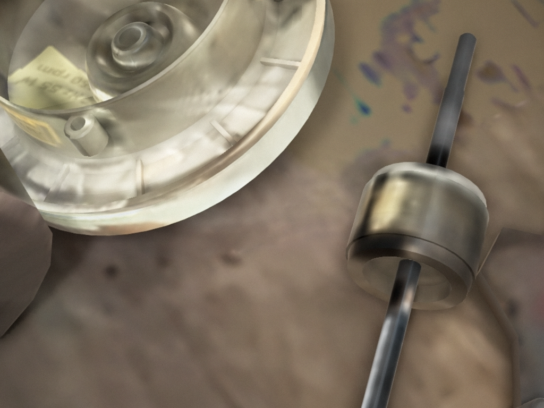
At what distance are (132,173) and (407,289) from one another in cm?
8.4

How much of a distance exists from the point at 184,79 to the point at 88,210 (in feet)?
0.143

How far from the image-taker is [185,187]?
29.2 cm

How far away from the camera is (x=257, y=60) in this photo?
0.307 metres

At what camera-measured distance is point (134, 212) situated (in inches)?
11.69

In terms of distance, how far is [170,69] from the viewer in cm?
28.6

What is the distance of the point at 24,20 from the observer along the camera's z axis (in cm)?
34.5

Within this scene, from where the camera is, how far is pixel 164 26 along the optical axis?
0.332m

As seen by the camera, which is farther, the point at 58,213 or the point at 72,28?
the point at 72,28

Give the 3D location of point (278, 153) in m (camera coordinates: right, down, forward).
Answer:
(0.002, -0.014, 0.304)

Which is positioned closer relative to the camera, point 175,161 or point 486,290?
point 175,161

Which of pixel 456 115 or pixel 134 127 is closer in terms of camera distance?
pixel 134 127

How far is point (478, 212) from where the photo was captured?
313mm

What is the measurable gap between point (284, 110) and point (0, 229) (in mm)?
82

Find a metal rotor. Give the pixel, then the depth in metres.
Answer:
[439, 236], 0.302 metres

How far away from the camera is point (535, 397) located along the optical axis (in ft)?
1.010

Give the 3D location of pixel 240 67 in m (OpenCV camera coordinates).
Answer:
(-0.009, -0.038, 0.303)

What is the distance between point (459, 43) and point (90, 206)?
135 millimetres
